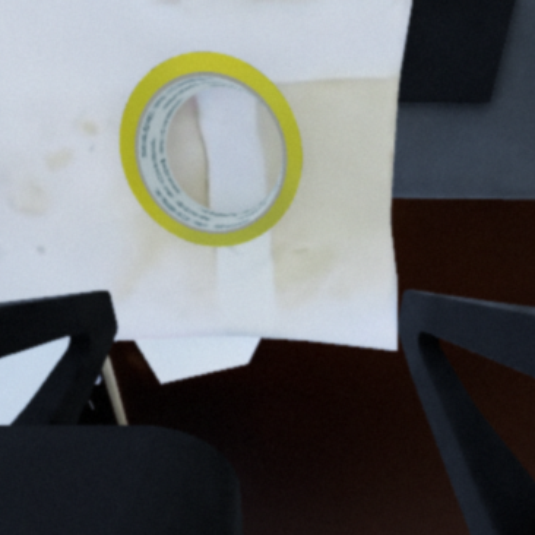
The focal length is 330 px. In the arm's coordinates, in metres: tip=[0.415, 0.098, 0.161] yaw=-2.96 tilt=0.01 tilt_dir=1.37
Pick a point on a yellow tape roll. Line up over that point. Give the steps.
Yellow tape roll: at (171, 84)
Going straight down, the gripper lands at: (267, 227)
Gap right in the picture: about -0.046 m
Gap up in the picture: about 0.070 m
Picture right, in the arm's axes = (cos(yaw), sin(yaw)) = (cos(-2.96), sin(-2.96)) = (-0.984, -0.181)
Picture up, in the arm's axes = (-sin(yaw), cos(yaw)) = (0.181, -0.984)
Move = gap right * picture right + gap up * picture up = -0.046 * (-0.984, -0.181) + 0.070 * (0.181, -0.984) = (0.058, -0.061) m
Target = tip + move = (0.415, 0.098) + (0.058, -0.061) = (0.473, 0.037) m
Length of the move = sqrt(0.058^2 + (-0.061)^2) = 0.084 m
Already lined up (within 0.02 m)? 0.084 >= 0.02, so no
